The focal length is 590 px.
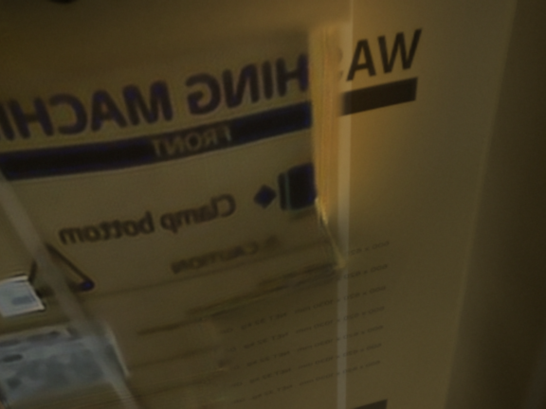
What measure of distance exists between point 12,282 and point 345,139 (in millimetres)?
390

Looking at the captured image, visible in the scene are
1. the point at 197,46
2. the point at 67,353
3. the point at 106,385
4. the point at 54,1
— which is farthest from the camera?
the point at 106,385

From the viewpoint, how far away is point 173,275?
67.7 centimetres

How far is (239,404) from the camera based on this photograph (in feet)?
2.824

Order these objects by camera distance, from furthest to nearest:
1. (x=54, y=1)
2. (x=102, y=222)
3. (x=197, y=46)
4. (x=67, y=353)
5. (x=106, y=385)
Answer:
(x=106, y=385), (x=67, y=353), (x=102, y=222), (x=197, y=46), (x=54, y=1)

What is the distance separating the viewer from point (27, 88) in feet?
1.718

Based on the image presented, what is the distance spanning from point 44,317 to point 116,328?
81mm

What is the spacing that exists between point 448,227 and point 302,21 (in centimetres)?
33.6

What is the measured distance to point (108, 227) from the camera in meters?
0.621

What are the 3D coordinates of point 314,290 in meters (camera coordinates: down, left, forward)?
(0.109, -0.052, 0.744)

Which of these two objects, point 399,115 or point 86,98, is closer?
point 86,98

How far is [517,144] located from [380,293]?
27.7cm

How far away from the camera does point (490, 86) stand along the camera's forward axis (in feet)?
1.997

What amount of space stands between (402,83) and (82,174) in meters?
0.328

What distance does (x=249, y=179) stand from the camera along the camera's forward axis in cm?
61.7

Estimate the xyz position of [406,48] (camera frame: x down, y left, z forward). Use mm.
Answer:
(-151, -129, 564)

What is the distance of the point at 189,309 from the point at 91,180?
0.703 feet

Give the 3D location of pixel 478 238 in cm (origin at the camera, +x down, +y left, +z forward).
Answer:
(4.2, -25.7, 72.3)

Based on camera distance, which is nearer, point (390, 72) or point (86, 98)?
point (86, 98)

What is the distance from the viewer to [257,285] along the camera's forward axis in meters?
0.716

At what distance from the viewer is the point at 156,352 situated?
755mm

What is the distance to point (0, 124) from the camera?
541 mm

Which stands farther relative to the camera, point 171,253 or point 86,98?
point 171,253
